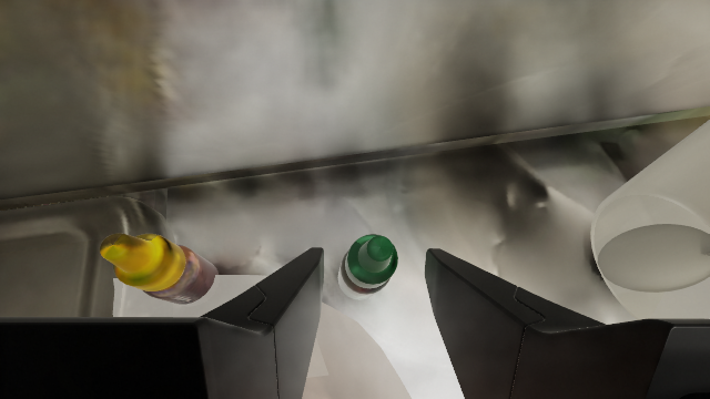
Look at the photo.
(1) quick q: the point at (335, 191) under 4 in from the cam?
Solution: Nope.
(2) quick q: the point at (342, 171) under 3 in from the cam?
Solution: Nope.
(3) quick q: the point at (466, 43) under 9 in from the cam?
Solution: Yep.
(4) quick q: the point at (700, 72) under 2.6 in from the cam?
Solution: Nope.
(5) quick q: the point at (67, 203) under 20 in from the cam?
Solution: Yep.
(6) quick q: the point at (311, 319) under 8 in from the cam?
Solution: Yep.
